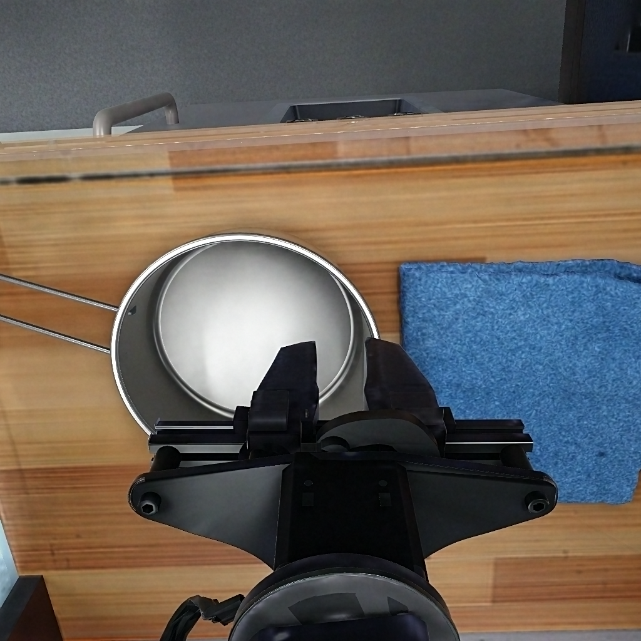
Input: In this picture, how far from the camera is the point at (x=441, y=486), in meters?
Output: 0.15 meters.
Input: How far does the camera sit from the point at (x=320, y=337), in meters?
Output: 0.27 meters.
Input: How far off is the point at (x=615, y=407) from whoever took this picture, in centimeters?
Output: 27 centimeters.
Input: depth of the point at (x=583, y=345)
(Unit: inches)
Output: 10 inches.
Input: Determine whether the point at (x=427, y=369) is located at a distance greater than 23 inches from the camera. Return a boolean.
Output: False
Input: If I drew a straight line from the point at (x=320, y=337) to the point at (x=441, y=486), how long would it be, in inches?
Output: 5 inches.
